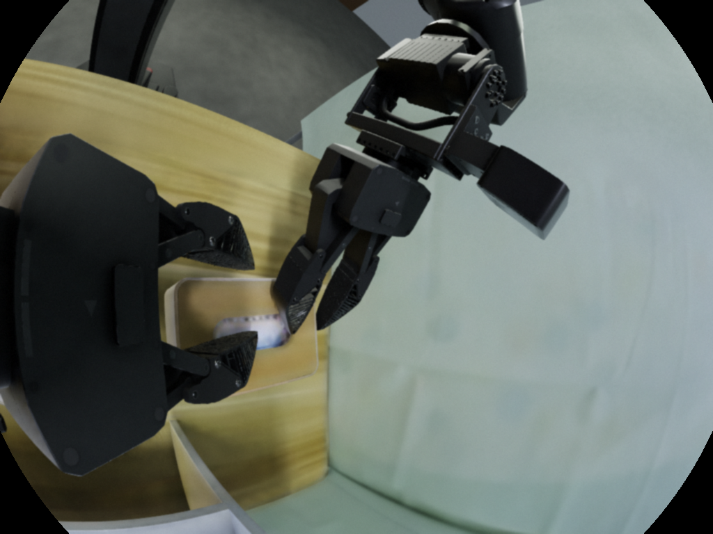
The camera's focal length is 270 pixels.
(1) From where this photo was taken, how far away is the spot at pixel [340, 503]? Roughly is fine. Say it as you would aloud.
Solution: Thirty-one centimetres
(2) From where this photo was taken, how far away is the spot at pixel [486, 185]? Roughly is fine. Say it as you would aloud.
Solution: Thirteen centimetres
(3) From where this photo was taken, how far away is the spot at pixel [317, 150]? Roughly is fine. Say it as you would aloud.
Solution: Sixty centimetres
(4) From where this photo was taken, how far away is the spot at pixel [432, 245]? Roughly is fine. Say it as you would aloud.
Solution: Thirty-three centimetres
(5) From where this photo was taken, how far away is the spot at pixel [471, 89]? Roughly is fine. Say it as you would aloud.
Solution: Fourteen centimetres
